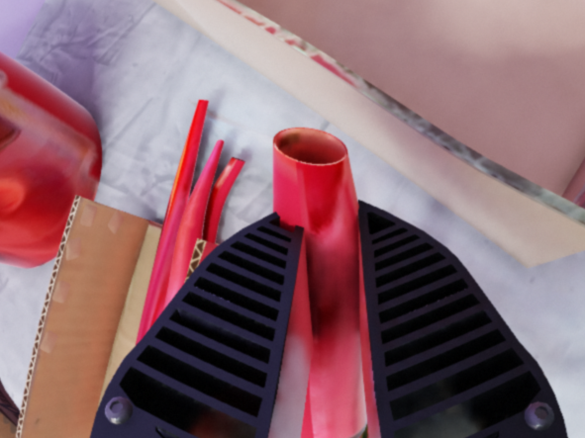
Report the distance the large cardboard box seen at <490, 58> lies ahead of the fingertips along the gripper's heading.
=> Approximately 7.4 inches.
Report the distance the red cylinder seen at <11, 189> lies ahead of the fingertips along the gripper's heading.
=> Approximately 5.1 inches.
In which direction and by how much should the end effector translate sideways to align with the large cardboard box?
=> Probably 3.1 inches to the right.
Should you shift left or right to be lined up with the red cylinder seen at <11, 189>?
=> The red cylinder seen at <11, 189>? left.
